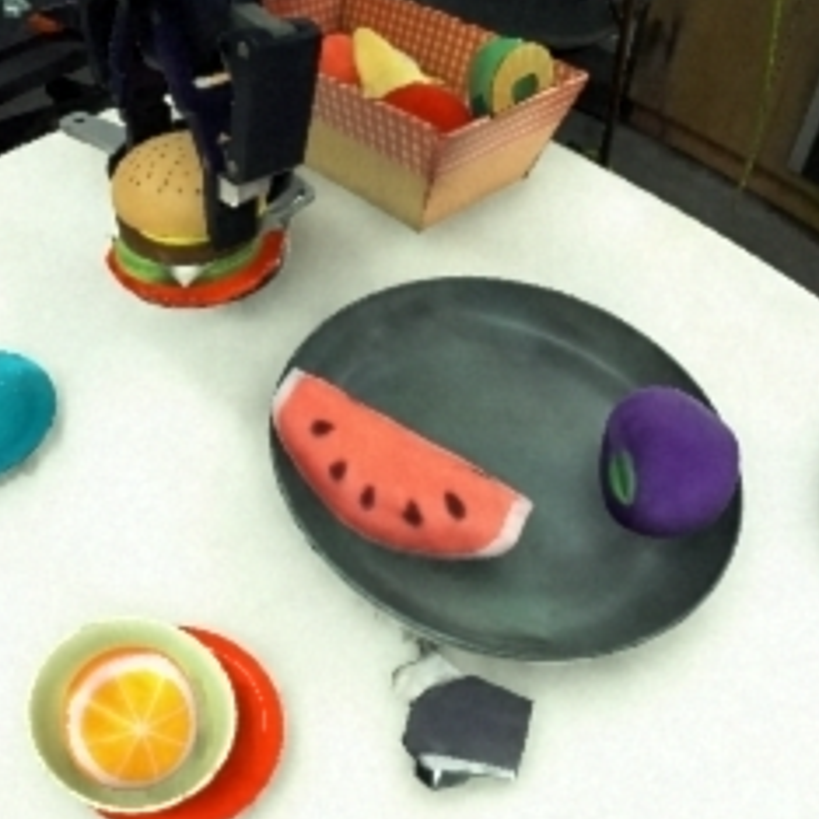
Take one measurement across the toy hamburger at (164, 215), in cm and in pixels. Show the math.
Physical size ≈ 7.5 cm
Edge pixels: (115, 175), (251, 287)
Size in the image = √((251 - 115)² + (287 - 175)²) = 176 px
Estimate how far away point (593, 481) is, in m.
0.42
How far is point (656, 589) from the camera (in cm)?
37.9
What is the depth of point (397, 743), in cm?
34.0
